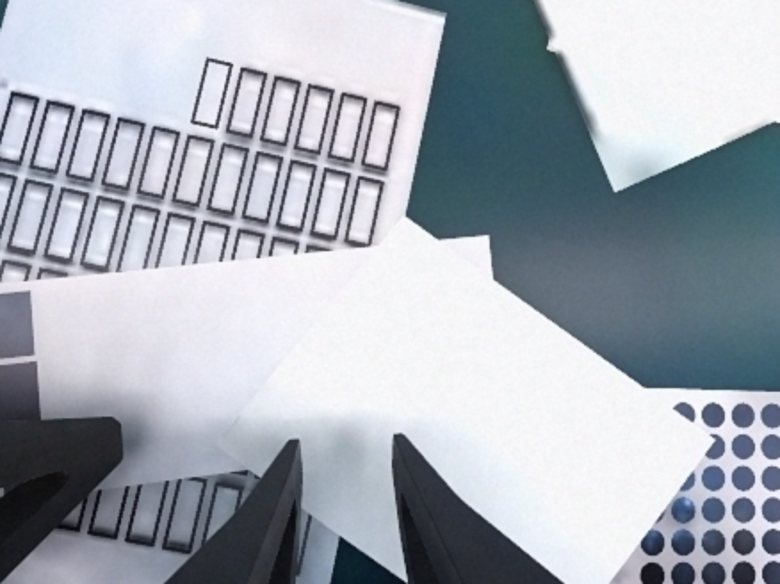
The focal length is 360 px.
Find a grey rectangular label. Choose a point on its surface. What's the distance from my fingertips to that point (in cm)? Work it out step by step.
Where the fingertips would meet: at (347, 453), depth ~ 10.4 cm
Grey rectangular label: at (13, 312), depth ~ 13.0 cm
Ahead = object depth - fingertip depth = 13.0 - 10.4 = 2.6 cm
Right of the fingertips ~ -12.2 cm
Down from the fingertips ~ -3.9 cm
Total distance = sqrt(ahead**2 + right**2 + down**2) = sqrt(2.6**2 + (-12.2)**2 + (-3.9)**2) = 13.1 cm
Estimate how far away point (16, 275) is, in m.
0.13
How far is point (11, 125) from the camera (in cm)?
13.6
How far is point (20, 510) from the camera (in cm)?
8.8
